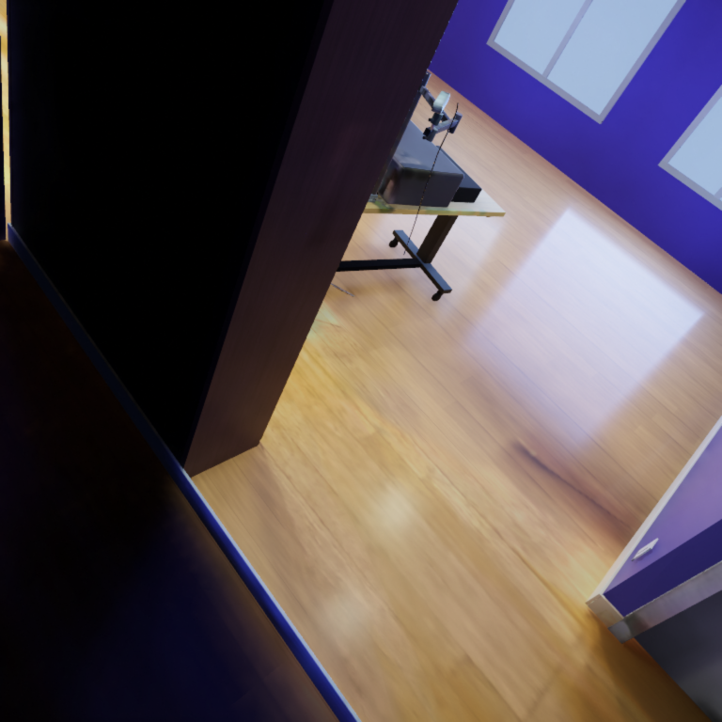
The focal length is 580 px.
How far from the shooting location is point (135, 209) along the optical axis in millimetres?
1796

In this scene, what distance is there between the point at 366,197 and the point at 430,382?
5.397 feet

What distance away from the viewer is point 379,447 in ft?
8.74

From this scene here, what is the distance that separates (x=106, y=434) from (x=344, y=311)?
1.48 metres

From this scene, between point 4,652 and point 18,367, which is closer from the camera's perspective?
point 4,652

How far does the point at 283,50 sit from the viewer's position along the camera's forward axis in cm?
119.4

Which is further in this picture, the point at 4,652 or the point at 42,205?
the point at 42,205

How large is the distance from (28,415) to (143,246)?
81.9 cm

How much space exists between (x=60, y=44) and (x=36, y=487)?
143.0 centimetres

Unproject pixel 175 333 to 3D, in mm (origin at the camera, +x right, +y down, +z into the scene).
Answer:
(-590, -88, 1850)

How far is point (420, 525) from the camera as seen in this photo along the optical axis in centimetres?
245.5

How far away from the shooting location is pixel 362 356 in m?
3.05

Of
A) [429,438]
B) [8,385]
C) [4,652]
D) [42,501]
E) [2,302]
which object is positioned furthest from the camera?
[429,438]

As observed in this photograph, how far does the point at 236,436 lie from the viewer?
2204 millimetres

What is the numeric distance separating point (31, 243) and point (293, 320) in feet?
4.64

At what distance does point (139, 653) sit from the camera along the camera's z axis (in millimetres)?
1740

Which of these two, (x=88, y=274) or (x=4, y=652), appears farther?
(x=88, y=274)

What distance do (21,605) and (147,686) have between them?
0.44 metres

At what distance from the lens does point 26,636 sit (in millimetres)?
1661

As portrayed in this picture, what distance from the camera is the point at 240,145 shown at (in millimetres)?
1372

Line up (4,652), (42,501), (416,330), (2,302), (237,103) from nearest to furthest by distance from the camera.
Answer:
(237,103) → (4,652) → (42,501) → (2,302) → (416,330)

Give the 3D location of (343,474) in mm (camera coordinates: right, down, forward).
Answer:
(-74, 483, 2482)

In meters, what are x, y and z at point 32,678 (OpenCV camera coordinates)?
(-0.904, 0.873, 1.602)
